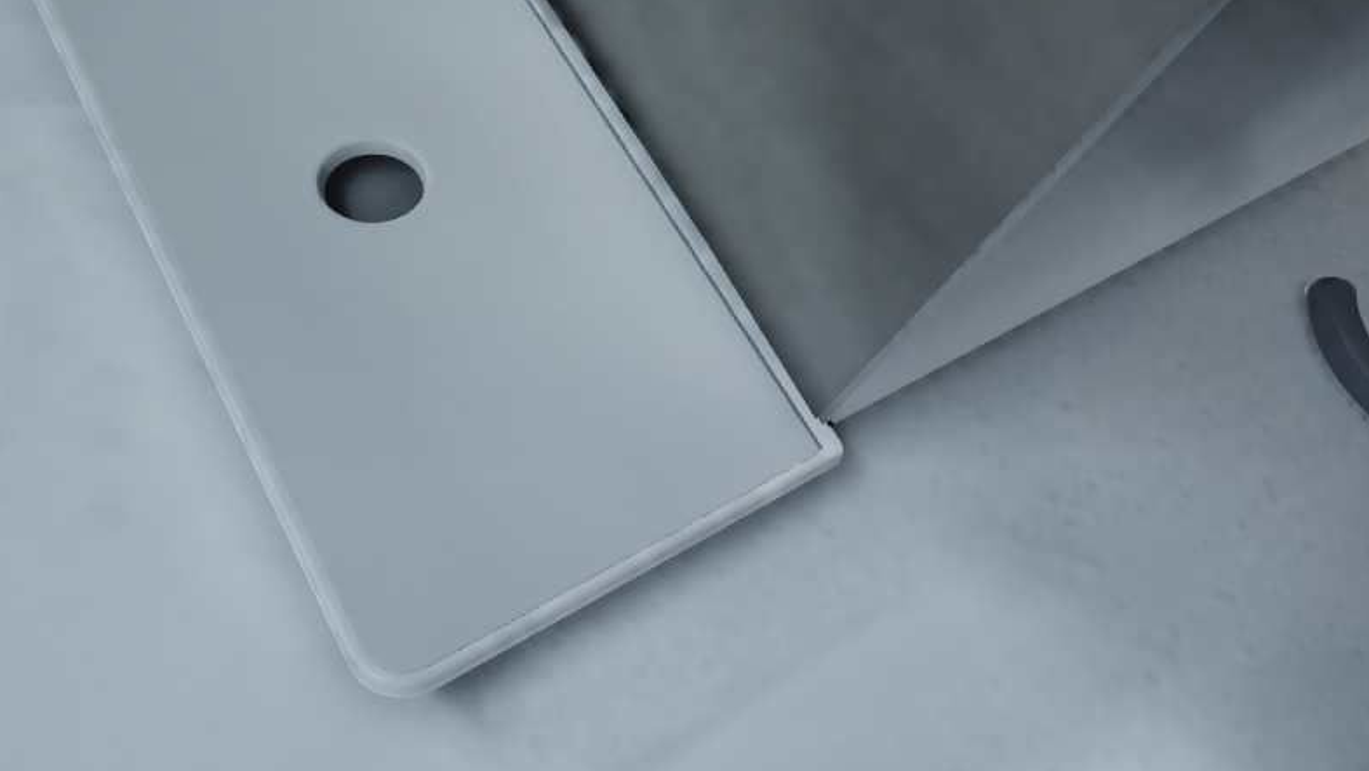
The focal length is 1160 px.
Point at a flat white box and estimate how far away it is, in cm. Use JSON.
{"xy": [315, 223], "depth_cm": 22.4}
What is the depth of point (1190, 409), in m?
0.295
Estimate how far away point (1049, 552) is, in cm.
26.2
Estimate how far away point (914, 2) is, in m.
0.174
